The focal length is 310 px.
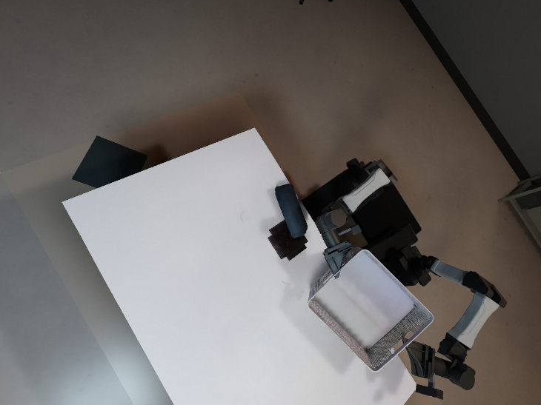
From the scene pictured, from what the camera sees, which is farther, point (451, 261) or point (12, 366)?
point (451, 261)

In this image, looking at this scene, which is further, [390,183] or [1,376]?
[1,376]

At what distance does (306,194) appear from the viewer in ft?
7.383

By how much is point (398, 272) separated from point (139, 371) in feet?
4.495

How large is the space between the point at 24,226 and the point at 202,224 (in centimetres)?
107.8

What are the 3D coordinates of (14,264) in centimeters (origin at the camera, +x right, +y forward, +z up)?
(-122.8, 151.4, -29.8)

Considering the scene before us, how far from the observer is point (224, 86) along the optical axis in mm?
2277

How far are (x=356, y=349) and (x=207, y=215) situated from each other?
71.1cm

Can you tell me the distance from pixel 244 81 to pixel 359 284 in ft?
5.845

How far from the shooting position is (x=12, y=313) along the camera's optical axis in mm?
1455

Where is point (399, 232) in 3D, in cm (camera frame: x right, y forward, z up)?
(68.5, 167.0, -15.7)

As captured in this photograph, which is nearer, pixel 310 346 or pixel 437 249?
pixel 310 346

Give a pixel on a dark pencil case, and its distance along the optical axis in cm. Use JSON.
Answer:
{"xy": [290, 212], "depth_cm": 121.5}

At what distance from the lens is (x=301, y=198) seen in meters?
2.227

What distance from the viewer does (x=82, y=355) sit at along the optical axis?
4.922ft

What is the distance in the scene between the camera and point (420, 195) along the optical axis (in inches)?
105.22

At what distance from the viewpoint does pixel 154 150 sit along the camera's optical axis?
194.1 centimetres

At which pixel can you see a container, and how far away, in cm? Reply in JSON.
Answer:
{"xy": [344, 302], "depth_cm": 116.7}

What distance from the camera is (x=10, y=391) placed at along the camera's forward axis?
137.1 cm
